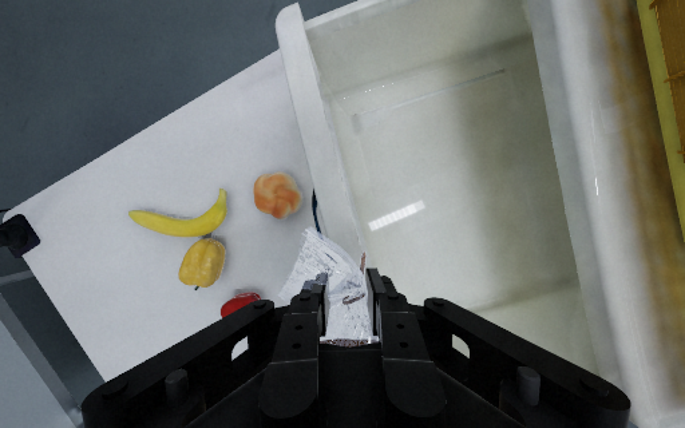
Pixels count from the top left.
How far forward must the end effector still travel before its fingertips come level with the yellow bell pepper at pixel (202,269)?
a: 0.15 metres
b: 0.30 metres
b
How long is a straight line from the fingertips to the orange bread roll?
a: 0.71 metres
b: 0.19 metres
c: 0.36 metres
c
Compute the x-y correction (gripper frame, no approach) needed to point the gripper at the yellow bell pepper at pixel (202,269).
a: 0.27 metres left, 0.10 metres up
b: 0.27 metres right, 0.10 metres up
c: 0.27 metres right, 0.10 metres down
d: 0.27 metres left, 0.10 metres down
d
